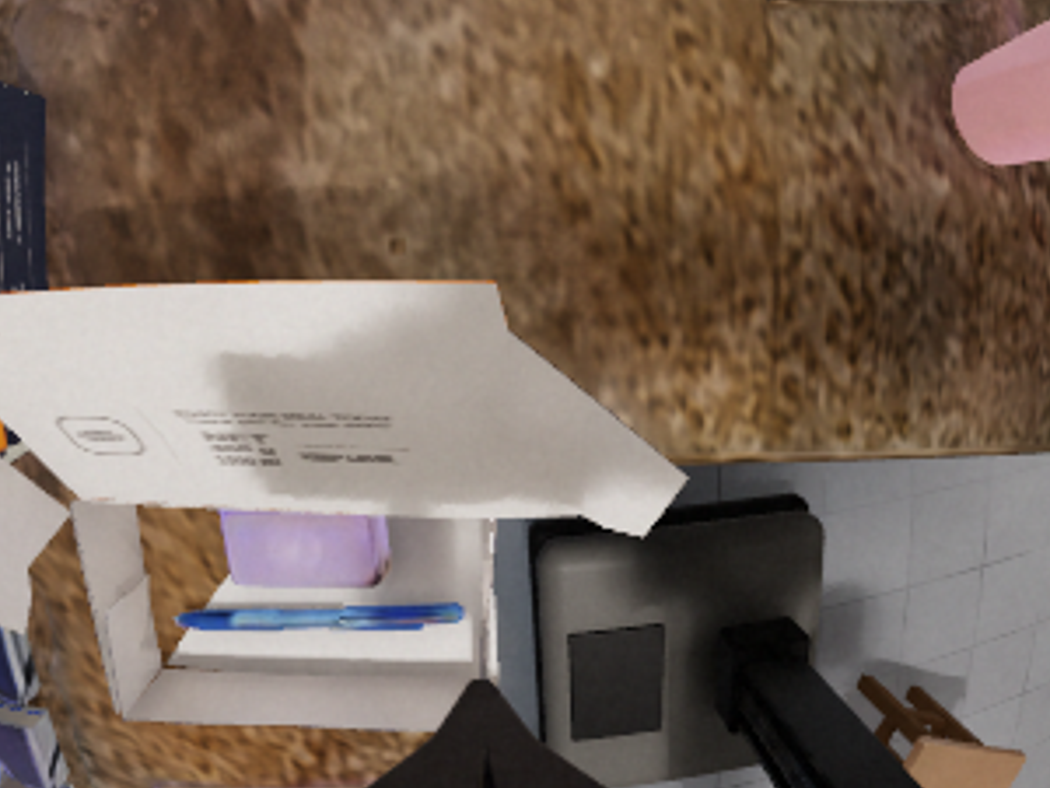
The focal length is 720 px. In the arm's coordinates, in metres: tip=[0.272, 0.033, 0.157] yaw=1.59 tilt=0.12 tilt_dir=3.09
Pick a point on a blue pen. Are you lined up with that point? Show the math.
Blue pen: at (432, 611)
Spot straight below the gripper: (473, 510)
Error right in the image: about -0.018 m
Error up in the image: about -0.066 m
Image right, in the arm's axes = (cos(yaw), sin(yaw)) = (cos(1.59), sin(1.59)) = (-0.019, 1.000)
Image up, in the arm's axes = (-sin(yaw), cos(yaw)) = (-1.000, -0.019)
Move = error right * image right + error up * image up = -0.018 * (-0.019, 1.000) + (-0.066) * (-1.000, -0.019) = (0.066, -0.017) m
Goal = tip + move = (0.272, 0.033) + (0.066, -0.017) = (0.338, 0.016) m
Length of the move = sqrt(0.066^2 + (-0.017)^2) = 0.068 m
Lined up (within 0.02 m)? 0.068 >= 0.02, so no
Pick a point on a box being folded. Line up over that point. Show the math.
Box being folded: at (505, 436)
Spot straight below the gripper: (473, 510)
Error right in the image: about 0.009 m
Error up in the image: about 0.037 m
Image right, in the arm's axes = (cos(yaw), sin(yaw)) = (cos(1.59), sin(1.59)) = (-0.019, 1.000)
Image up, in the arm's axes = (-sin(yaw), cos(yaw)) = (-1.000, -0.019)
Move = error right * image right + error up * image up = 0.009 * (-0.019, 1.000) + 0.037 * (-1.000, -0.019) = (-0.037, 0.008) m
Goal = tip + move = (0.272, 0.033) + (-0.037, 0.008) = (0.235, 0.041) m
Length of the move = sqrt((-0.037)^2 + 0.008^2) = 0.038 m
Lined up already (within 0.02 m)? 0.038 >= 0.02, so no
